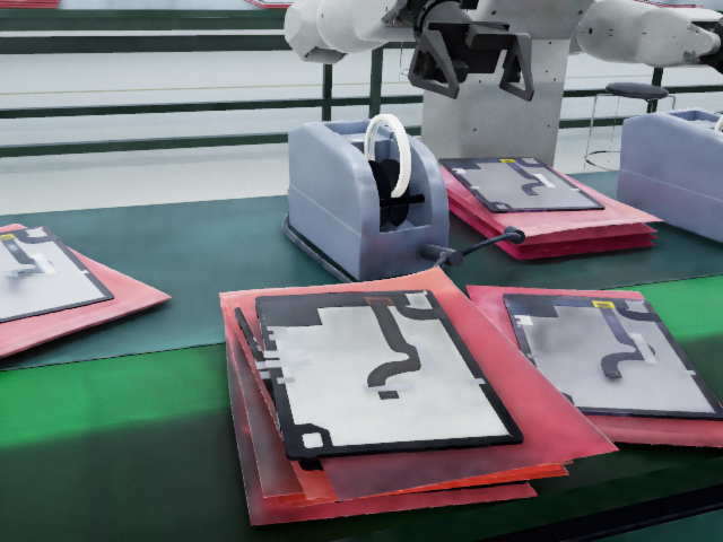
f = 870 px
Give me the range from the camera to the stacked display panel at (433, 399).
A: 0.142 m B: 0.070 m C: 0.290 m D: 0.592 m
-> D
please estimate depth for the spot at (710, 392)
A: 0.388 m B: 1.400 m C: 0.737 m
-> C
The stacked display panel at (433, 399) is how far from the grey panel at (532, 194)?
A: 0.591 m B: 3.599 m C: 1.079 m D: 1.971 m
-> A
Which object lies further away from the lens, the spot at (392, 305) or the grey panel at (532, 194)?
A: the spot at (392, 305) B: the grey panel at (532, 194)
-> B
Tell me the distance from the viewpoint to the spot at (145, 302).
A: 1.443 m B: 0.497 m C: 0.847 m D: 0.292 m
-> C
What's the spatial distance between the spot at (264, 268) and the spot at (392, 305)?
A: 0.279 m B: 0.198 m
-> A
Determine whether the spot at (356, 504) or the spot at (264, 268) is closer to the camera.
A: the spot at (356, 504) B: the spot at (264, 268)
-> A
